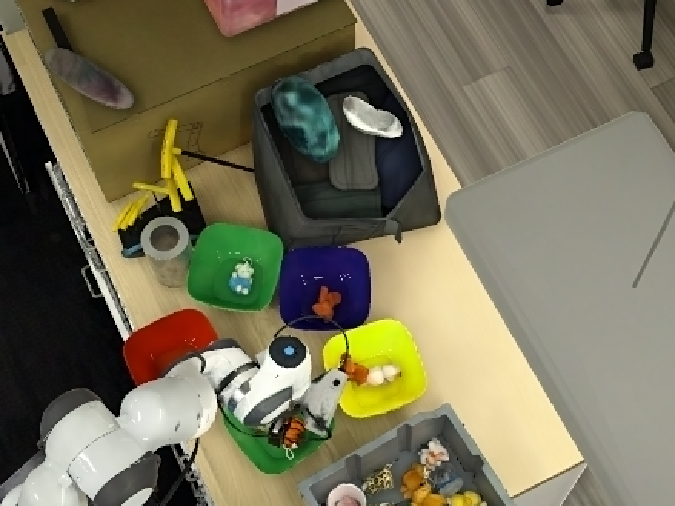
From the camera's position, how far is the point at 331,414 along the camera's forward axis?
2.360 meters

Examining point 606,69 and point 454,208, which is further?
point 606,69

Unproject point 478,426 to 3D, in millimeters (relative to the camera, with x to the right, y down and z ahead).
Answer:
(301, 369, 2596)

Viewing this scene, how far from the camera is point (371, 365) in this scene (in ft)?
8.706

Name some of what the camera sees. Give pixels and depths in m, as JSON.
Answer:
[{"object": "green bowl", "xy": [209, 266], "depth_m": 2.741}, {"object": "silver metal cylinder", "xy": [176, 240], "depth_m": 2.708}]

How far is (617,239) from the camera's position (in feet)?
3.469

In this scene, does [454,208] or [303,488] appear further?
[303,488]

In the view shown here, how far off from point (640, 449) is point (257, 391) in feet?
4.246

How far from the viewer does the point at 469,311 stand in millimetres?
2705

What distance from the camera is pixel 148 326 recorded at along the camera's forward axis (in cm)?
262.5

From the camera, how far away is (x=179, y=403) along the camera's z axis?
6.409 ft

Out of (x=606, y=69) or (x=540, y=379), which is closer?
(x=540, y=379)

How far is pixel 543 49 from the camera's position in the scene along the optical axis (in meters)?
4.024

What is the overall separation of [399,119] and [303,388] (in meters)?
0.647

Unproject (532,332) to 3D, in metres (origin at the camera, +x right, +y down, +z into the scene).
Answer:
(0.164, 0.067, 1.025)

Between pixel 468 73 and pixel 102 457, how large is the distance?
242.9cm

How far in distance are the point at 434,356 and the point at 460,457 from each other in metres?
0.243

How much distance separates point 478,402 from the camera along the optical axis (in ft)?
8.591
